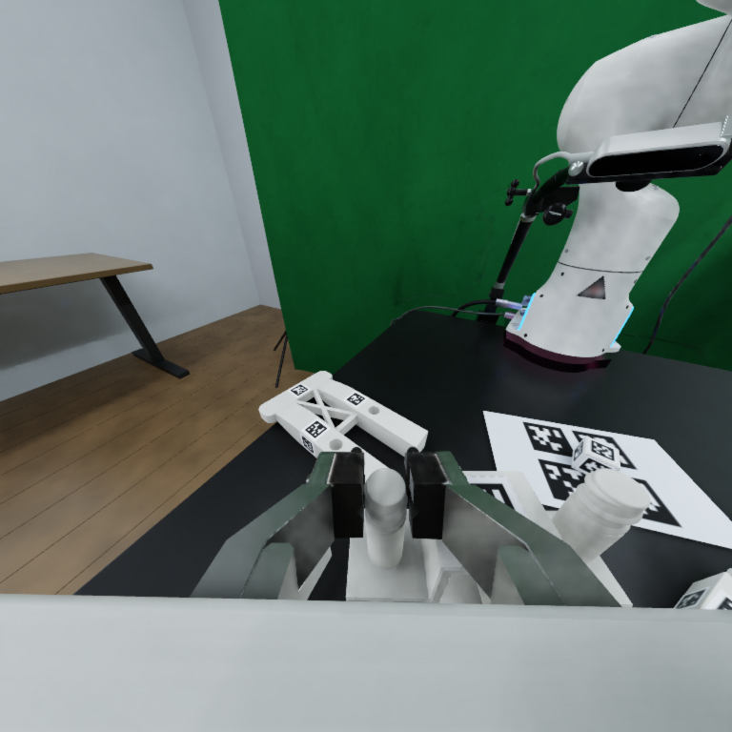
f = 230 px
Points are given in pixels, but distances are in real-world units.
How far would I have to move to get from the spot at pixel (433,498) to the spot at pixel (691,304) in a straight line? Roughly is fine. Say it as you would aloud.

one hundred eighteen centimetres

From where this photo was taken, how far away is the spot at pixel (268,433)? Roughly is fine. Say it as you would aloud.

thirty-one centimetres

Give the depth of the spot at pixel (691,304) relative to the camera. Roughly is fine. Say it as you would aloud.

sixty-nine centimetres

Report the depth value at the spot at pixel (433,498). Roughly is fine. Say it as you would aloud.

six centimetres

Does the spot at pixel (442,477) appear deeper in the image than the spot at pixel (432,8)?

no

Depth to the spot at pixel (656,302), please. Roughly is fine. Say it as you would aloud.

seventy-two centimetres

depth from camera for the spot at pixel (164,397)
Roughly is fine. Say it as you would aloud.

one hundred forty-three centimetres

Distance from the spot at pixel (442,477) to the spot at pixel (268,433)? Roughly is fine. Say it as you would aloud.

thirty centimetres

